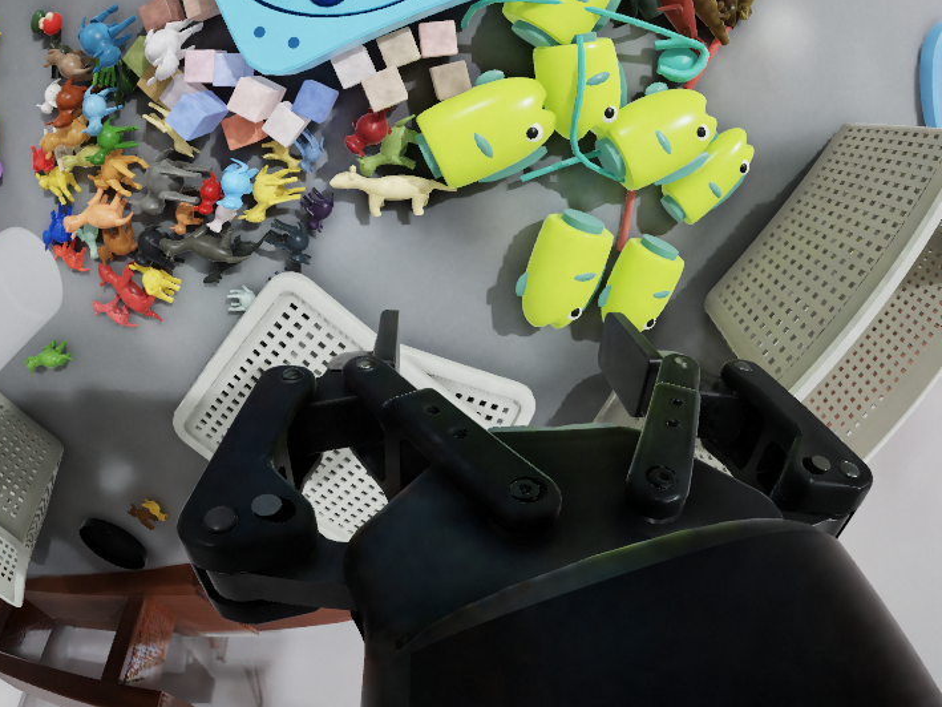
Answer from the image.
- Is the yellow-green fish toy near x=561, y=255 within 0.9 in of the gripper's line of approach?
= no
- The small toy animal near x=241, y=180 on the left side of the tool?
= yes
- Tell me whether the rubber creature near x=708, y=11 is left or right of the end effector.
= right
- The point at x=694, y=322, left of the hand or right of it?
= right
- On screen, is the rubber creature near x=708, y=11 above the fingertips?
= yes
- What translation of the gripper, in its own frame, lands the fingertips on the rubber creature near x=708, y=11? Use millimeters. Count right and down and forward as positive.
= 148, -157, 111
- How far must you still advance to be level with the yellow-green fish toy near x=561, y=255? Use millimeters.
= 104
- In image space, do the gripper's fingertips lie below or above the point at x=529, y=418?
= above
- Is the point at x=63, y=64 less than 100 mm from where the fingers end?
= no
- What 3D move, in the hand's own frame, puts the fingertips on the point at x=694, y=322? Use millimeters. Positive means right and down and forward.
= 189, 71, 152
